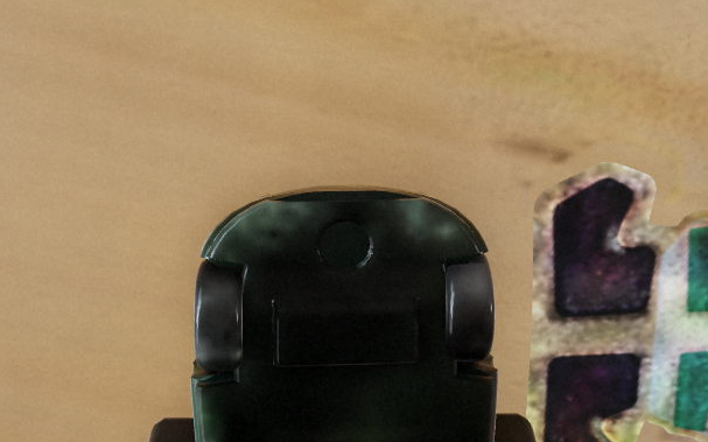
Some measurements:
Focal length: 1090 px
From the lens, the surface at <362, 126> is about 14 centimeters away.
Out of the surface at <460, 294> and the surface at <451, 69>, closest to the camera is the surface at <460, 294>.
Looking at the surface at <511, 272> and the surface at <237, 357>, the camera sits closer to the surface at <237, 357>.
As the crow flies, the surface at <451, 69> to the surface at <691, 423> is 7 centimeters.
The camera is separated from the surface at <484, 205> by 14 centimeters.
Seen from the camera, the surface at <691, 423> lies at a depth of 16 centimeters.
